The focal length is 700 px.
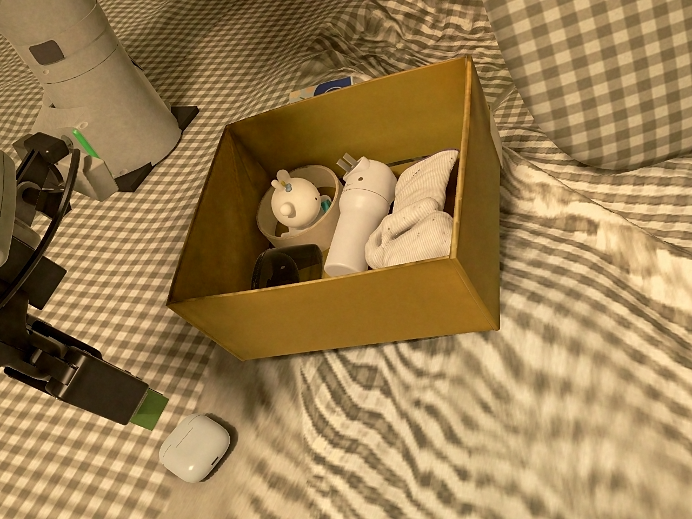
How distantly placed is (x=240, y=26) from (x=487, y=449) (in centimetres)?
89.2

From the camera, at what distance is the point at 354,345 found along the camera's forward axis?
54.9cm

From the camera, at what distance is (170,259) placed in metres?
0.755

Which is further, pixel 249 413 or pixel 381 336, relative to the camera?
pixel 249 413

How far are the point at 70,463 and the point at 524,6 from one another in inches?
21.15

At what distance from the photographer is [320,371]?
1.950 feet

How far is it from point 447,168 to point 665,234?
0.597ft

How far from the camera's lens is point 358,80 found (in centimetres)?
80.5

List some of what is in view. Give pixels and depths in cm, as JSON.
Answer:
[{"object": "white rounded case", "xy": [192, 458], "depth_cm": 54.6}]

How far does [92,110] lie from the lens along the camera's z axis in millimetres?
861

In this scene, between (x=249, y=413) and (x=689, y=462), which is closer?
(x=689, y=462)

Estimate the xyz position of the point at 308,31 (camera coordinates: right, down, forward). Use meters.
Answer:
(-0.055, -0.336, 1.039)

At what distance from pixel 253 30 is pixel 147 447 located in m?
0.752

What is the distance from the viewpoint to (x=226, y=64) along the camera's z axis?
3.514ft

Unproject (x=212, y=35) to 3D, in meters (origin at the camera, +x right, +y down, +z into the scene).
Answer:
(-0.220, -0.370, 1.162)

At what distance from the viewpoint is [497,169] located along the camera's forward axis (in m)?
0.574

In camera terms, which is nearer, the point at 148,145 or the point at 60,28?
the point at 60,28

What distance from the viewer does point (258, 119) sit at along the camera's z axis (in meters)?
0.612
